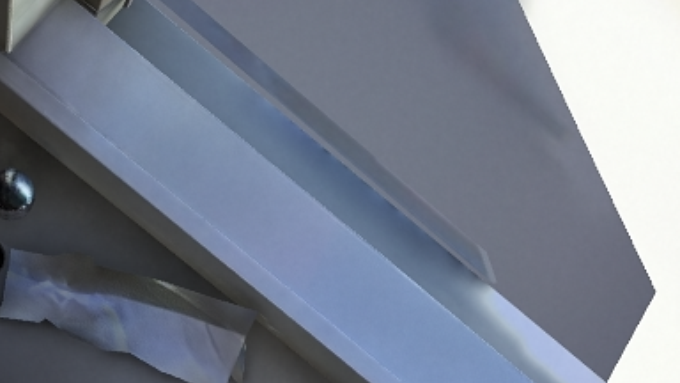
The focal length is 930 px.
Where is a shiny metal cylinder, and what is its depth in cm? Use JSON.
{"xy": [13, 194], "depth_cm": 83.4}
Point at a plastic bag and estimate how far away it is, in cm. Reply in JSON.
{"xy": [130, 305], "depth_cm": 86.3}
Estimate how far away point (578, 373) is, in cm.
103.9
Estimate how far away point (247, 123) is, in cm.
99.5
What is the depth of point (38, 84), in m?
0.822
